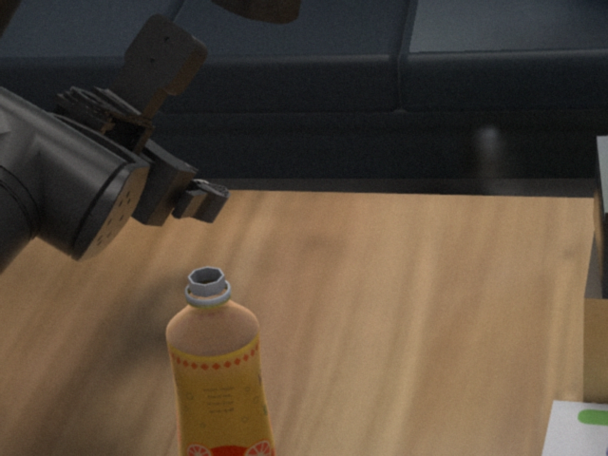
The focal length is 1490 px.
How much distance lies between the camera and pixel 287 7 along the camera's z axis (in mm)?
1357

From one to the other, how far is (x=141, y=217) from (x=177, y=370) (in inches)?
7.23

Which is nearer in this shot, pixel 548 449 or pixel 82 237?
pixel 82 237

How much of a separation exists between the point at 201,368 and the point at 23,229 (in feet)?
0.527

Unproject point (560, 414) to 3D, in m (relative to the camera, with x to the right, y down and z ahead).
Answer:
(0.203, 0.147, 1.172)

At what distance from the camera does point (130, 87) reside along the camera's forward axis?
115.0 centimetres

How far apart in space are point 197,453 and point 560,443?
0.926ft

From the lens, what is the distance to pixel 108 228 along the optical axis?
3.337ft

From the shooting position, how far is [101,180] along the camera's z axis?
39.02 inches

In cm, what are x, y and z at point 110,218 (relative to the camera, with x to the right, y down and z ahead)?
(-13.0, -0.6, 100.1)

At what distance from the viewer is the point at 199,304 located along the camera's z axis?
3.378 ft

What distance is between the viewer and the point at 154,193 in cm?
118.6

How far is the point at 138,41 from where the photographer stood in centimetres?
115.5

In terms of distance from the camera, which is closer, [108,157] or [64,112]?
[108,157]

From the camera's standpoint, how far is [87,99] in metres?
1.091

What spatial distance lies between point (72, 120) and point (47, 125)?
7.8 cm

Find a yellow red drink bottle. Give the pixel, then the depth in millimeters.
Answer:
(201,373), 1037 millimeters

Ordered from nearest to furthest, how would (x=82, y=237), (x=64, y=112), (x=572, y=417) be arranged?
(x=82, y=237) < (x=64, y=112) < (x=572, y=417)
